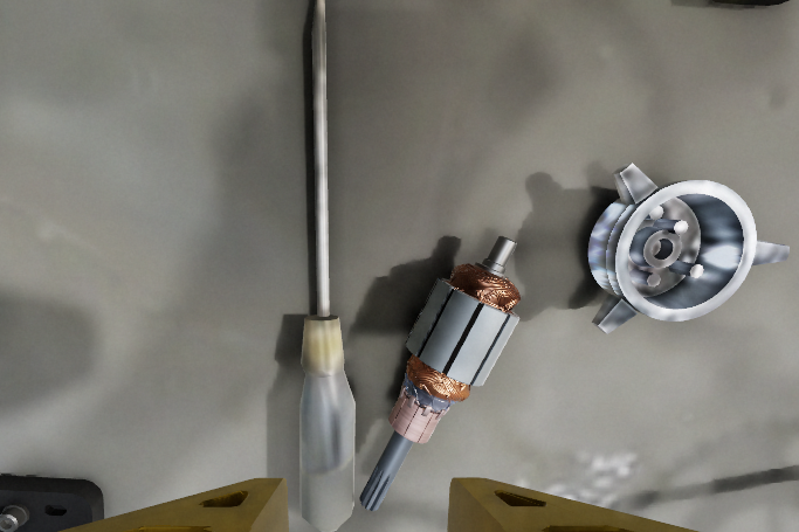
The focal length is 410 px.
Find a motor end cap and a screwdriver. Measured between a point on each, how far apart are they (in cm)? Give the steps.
Motor end cap: pixel (684, 240), depth ≈ 18.4 cm
Screwdriver: pixel (323, 450), depth ≈ 18.2 cm
Difference in the image plane ≈ 18.6 cm
Depth difference = 18.4 - 18.2 = 0.2 cm
Straight-line distance = √(difference in the image plane² + depth difference²) = √(18.6² + 0.2²) = 18.6 cm
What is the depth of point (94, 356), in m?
0.197
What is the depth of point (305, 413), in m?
0.183
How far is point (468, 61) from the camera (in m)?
0.175
